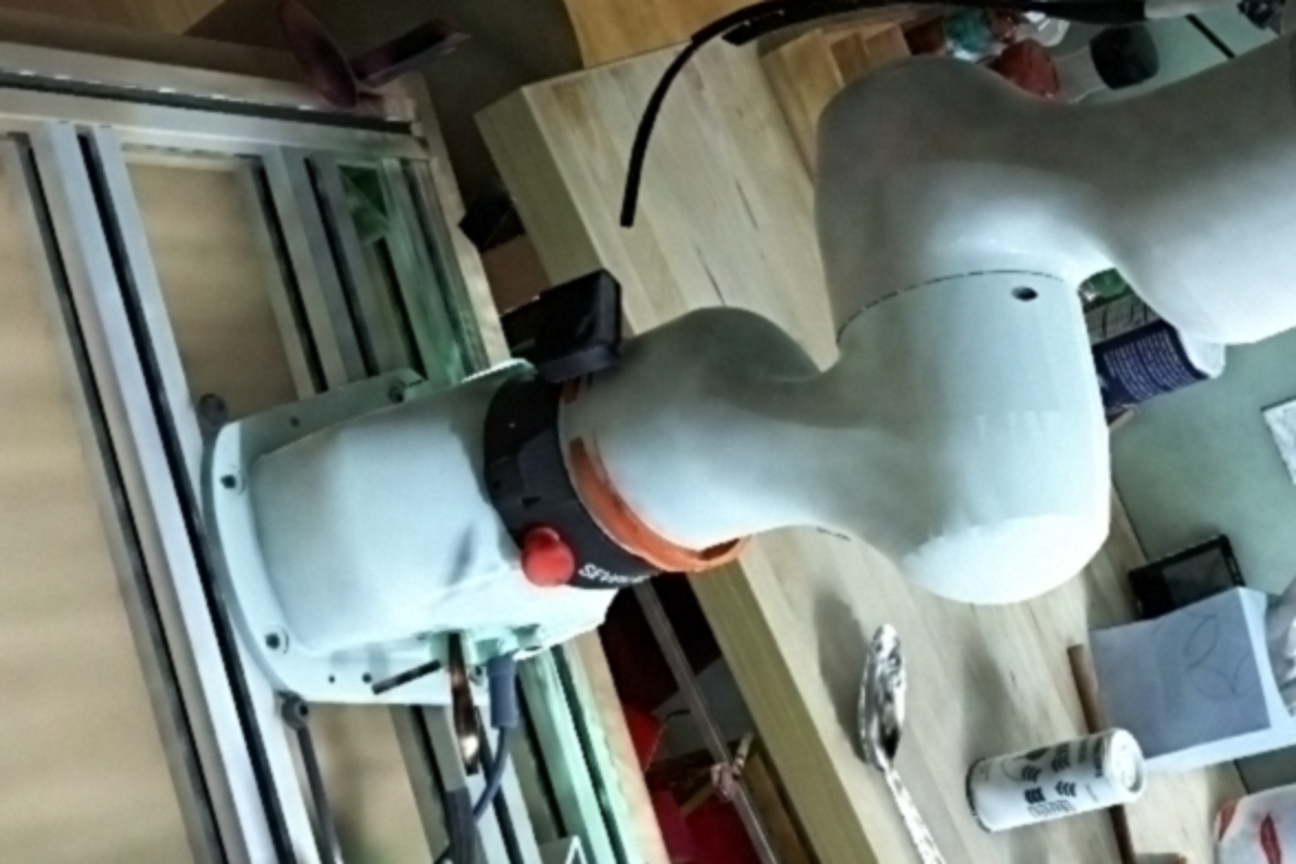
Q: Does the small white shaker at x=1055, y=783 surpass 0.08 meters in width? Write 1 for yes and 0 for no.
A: 0
